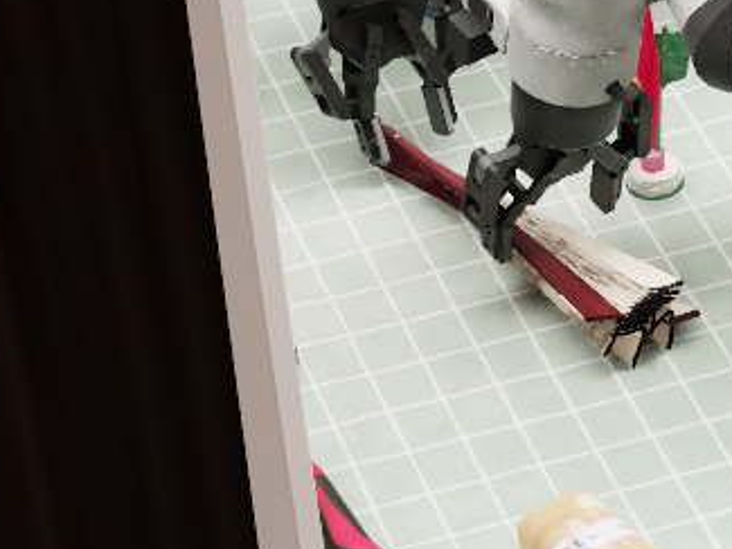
1. Depth of point (393, 331) from the viewer? (in m) Roughly is fine. Tell me briefly.
Measured from the camera, point (393, 331) is 2.7 meters away.
2. How far is the folding fan located at (618, 286) from where the picture was taken? (in m) Roughly is fine. Tell me briefly.
Looking through the camera, the folding fan located at (618, 286) is about 2.7 meters away.
3. From this vantage point, how far off is point (708, 471)? (in m) Roughly is fine. Tell me briefly.
The distance from the camera to point (708, 471) is 2.6 meters.
4. I want to know how far point (347, 340) is from the camera. (in m) Roughly is fine. Tell me briefly.
The z-distance from the camera to point (347, 340) is 2.7 meters.
5. What's the distance from my viewpoint to point (550, 496)? (in m) Roughly is fine. Tell me briefly.
From where the picture was taken, point (550, 496) is about 2.6 meters away.
6. distance camera point (480, 453)
(in m) Roughly is fine. Tell me briefly.
Looking through the camera, point (480, 453) is about 2.6 meters away.
